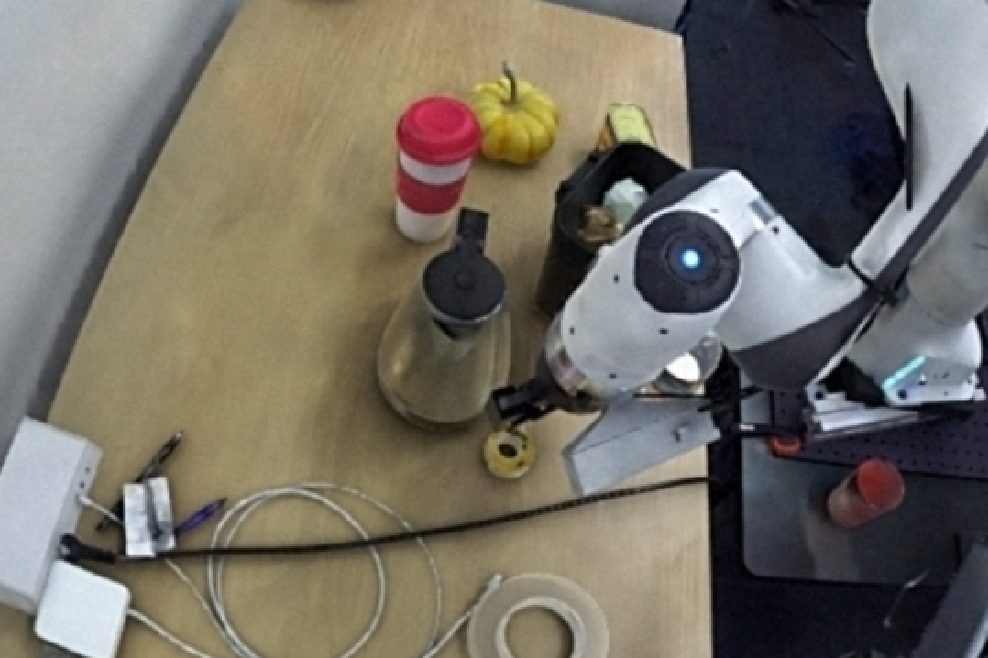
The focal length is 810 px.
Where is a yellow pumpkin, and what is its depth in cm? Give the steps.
Pixel: (514, 109)
Edge pixels: (476, 86), (544, 153)
Size in the image = √((544 - 476)² + (153 - 86)²) = 95 px
Actual size ≈ 13.7 cm
Depth = focal length · actual size / size in the image = 810 · 13.7 / 95 = 116.8 cm
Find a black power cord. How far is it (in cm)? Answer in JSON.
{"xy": [321, 547], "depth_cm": 70.9}
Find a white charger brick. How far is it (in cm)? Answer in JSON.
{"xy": [68, 603], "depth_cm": 57.5}
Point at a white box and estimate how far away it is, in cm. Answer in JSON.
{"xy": [30, 537], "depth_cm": 57.9}
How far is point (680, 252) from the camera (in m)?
0.492
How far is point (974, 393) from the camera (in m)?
1.055
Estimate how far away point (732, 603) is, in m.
1.615
